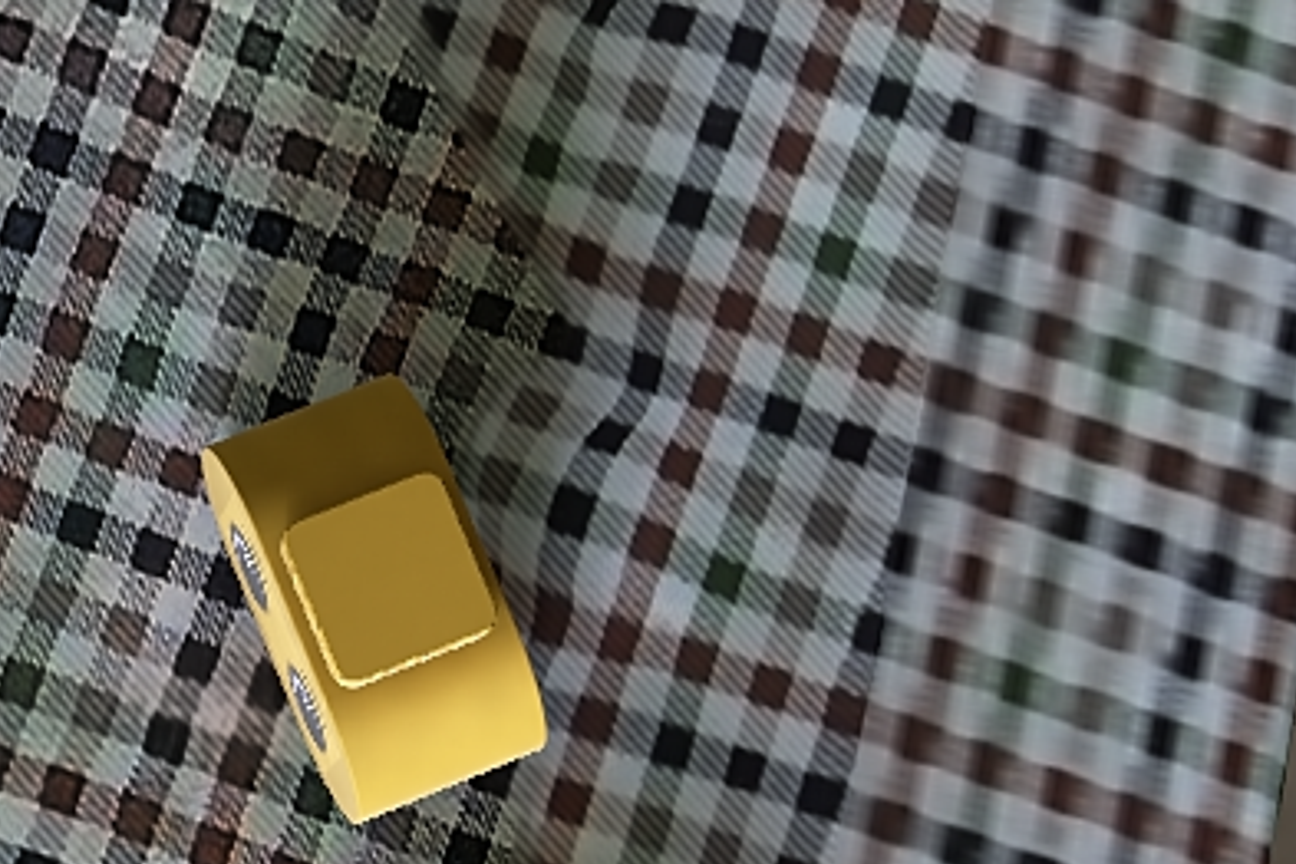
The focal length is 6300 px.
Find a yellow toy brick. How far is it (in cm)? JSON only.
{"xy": [390, 611], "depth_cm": 97.5}
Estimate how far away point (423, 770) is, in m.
0.985
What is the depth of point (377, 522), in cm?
97.6
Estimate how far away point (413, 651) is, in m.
0.974
